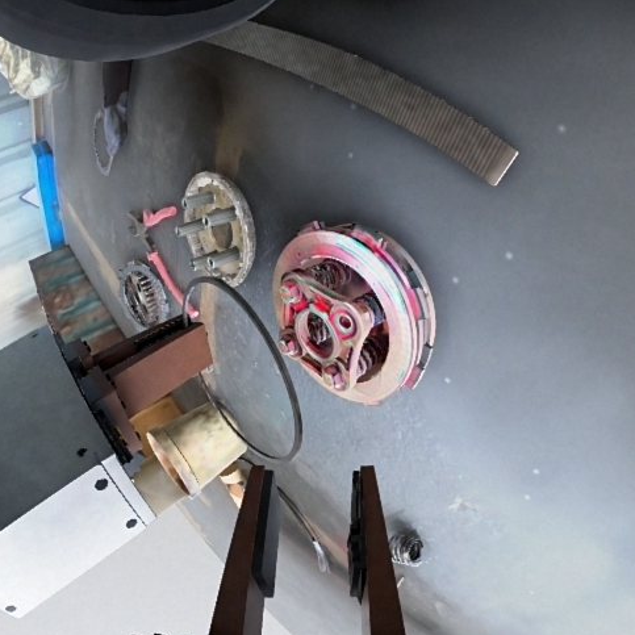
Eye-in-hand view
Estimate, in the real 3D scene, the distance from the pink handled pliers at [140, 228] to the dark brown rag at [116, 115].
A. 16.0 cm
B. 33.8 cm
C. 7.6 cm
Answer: A
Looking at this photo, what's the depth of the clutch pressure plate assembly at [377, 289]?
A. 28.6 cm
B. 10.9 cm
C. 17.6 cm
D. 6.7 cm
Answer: C
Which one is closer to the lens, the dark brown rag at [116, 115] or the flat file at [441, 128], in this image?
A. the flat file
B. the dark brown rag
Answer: A
